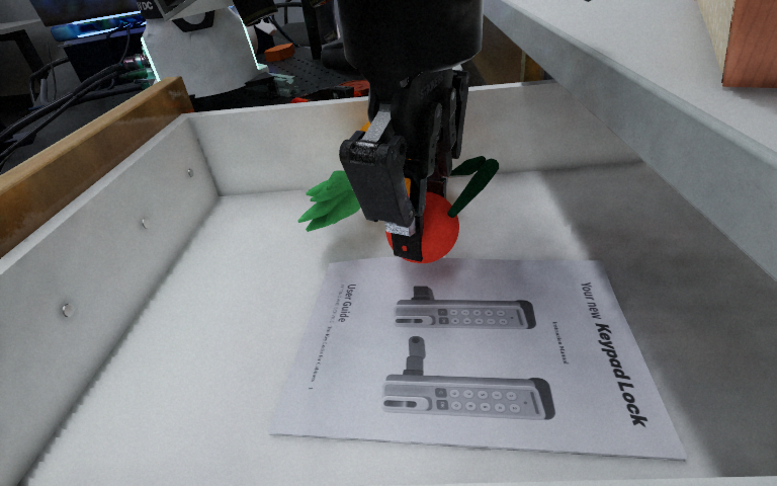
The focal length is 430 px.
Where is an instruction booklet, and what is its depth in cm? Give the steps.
Pixel: (503, 389)
Edge pixels: (301, 339), (644, 361)
Span in pixels = sqrt((644 - 301)**2 + (361 - 339)**2) = 344 px
Actual span ~ 21.4 cm
Distance = focal length * actual span / span in pixels = 430 * 21.4 / 344 = 26.8 cm
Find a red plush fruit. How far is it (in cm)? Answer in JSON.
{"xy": [437, 210], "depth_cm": 28.5}
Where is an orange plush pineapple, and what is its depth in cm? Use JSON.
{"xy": [328, 200], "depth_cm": 34.0}
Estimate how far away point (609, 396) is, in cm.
23.4
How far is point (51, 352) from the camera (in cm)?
25.8
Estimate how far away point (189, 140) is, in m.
0.437
